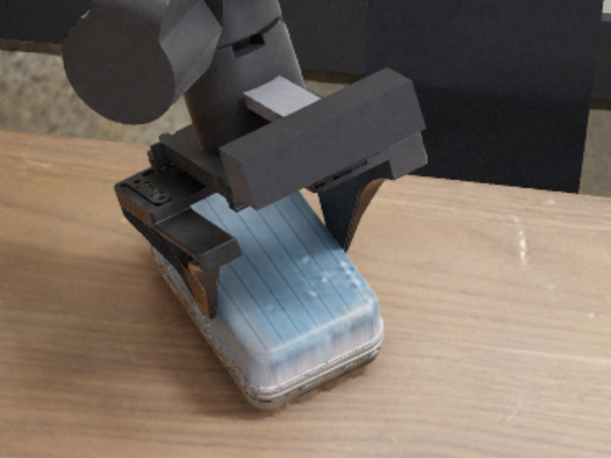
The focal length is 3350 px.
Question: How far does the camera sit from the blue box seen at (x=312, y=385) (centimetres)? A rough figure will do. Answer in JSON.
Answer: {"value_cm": 168}

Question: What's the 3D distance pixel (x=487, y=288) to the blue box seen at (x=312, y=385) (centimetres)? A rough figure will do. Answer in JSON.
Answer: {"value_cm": 12}

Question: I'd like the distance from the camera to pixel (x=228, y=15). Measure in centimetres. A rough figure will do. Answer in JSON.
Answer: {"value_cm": 155}

